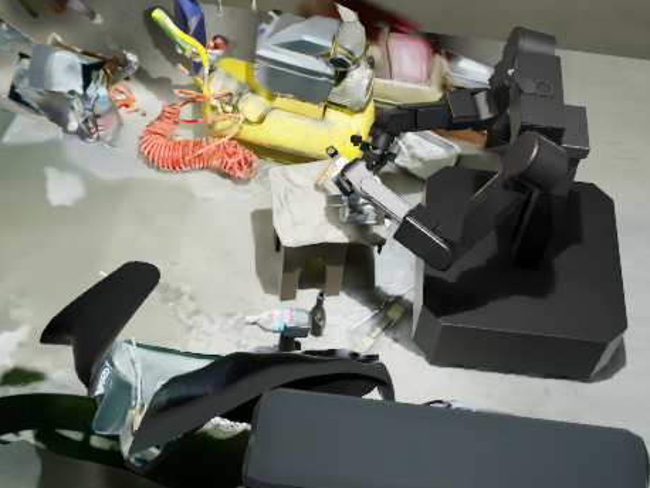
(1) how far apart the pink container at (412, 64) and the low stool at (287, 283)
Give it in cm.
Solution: 96 cm
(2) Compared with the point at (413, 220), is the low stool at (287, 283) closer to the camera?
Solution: no
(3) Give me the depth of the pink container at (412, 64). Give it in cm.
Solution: 359 cm
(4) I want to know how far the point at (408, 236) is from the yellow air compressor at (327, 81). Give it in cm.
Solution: 70 cm
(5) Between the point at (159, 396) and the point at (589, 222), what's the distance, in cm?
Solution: 154 cm
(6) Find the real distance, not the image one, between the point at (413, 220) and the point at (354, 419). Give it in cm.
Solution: 64 cm
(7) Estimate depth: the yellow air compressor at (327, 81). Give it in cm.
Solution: 316 cm
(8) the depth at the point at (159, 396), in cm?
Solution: 234 cm
